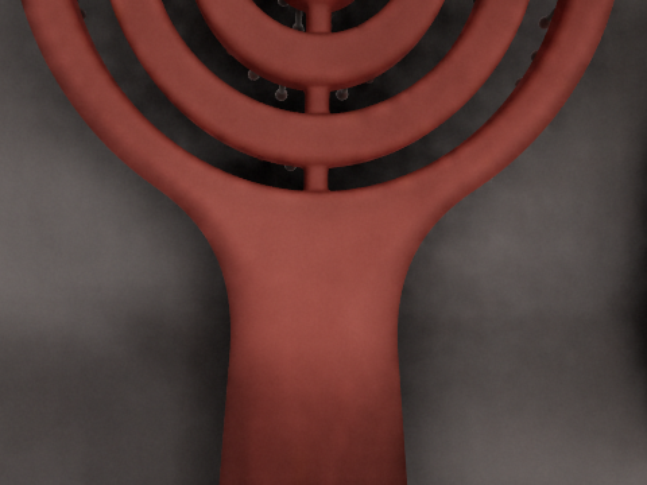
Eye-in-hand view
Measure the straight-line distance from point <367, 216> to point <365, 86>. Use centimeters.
About 3.6 centimeters.
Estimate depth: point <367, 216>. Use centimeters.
It's about 12.2 centimeters away.
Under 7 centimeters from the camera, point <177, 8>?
No
